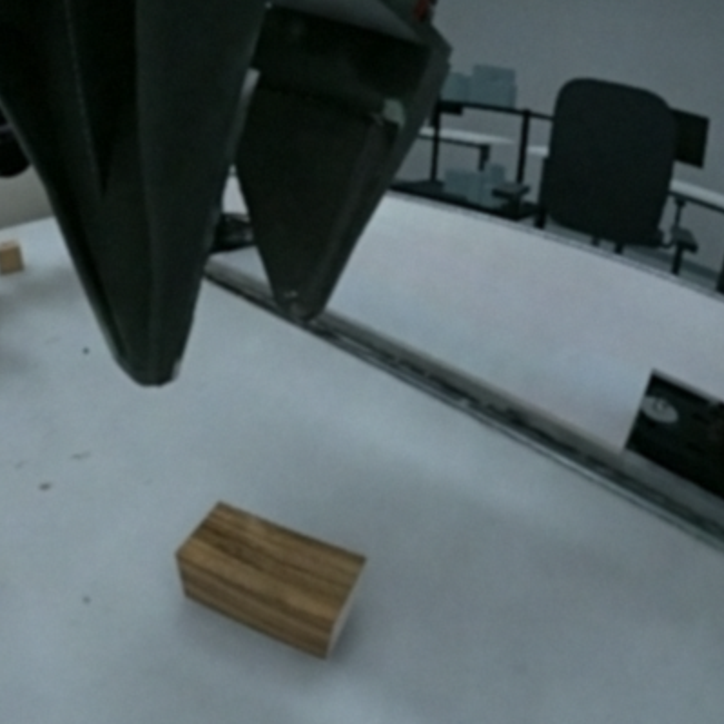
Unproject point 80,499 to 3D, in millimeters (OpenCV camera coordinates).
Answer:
(-126, 66, 191)

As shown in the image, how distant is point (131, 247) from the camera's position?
0.073m

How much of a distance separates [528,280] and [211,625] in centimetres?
44.8

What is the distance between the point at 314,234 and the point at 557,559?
0.174m

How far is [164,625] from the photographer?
5.86 inches

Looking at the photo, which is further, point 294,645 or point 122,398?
point 122,398

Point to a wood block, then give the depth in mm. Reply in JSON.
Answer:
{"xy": [224, 579], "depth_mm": 143}

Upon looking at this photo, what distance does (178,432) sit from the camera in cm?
24.3

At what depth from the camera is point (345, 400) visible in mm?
286

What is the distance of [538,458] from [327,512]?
0.398 feet

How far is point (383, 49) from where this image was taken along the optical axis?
0.102 metres

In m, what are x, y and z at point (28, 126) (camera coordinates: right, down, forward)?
(-0.059, -0.044, 0.066)

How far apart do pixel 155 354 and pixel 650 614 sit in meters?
0.218

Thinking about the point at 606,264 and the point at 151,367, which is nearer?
the point at 151,367

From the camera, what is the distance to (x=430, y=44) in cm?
9.7

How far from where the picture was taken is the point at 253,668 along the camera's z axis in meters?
0.142

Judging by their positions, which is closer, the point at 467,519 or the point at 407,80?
the point at 407,80

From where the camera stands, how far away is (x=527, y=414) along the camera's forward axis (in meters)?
0.304
